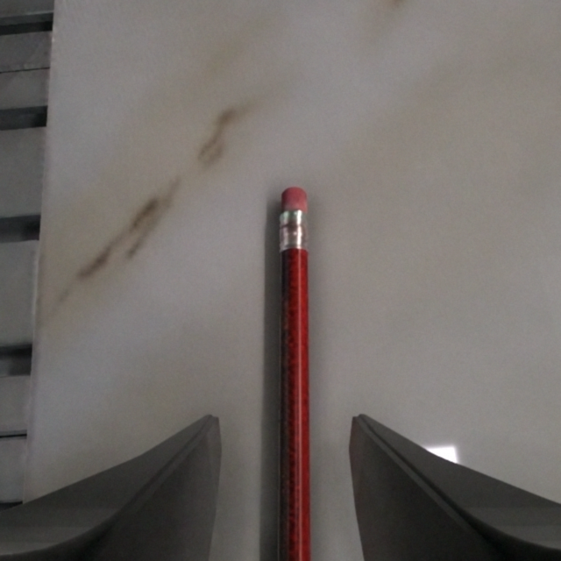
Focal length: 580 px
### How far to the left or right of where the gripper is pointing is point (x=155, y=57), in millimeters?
42 millimeters left.

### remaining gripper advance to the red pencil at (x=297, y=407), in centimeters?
Roughly 1.6 centimeters.

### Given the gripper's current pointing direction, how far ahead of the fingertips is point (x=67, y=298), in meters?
Roughly 0.049 meters.

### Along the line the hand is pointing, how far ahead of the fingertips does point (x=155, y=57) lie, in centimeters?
Roughly 12.1 centimeters.

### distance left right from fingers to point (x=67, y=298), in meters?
0.060 meters left.

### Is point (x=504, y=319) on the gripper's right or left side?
Right.

